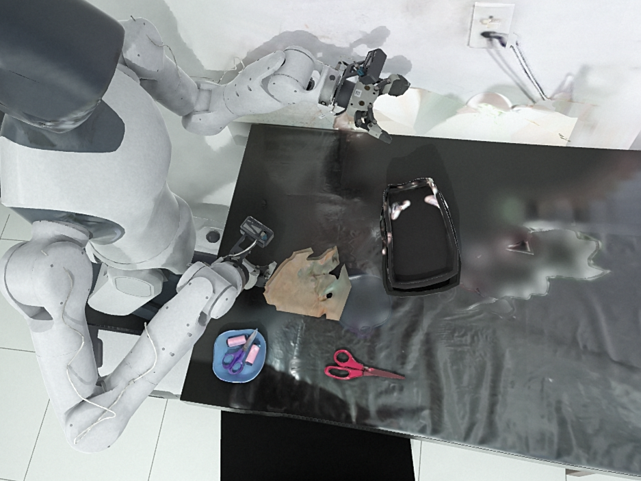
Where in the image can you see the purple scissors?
(243, 352)

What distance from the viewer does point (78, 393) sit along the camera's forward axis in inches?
40.22

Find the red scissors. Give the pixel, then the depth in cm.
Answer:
(358, 366), 135.0 cm

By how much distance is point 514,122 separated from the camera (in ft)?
4.835

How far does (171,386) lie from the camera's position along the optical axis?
1.861 m

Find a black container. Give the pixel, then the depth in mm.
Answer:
(421, 231), 1406 mm

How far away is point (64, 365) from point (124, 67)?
56.6 centimetres

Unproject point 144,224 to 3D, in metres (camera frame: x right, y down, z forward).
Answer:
(-0.348, -0.031, 1.167)

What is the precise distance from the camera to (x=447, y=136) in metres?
1.576

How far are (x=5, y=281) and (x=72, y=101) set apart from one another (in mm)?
372

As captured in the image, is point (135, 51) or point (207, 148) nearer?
point (135, 51)

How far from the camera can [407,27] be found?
1242 mm

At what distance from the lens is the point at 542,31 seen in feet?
3.913

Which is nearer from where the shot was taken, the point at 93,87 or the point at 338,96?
the point at 93,87

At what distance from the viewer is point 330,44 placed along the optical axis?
4.366ft

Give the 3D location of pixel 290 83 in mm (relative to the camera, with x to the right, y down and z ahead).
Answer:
(-61, -317, 1193)

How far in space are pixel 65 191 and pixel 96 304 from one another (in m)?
0.870

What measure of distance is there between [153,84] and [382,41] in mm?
503

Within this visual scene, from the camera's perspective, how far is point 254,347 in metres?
1.386
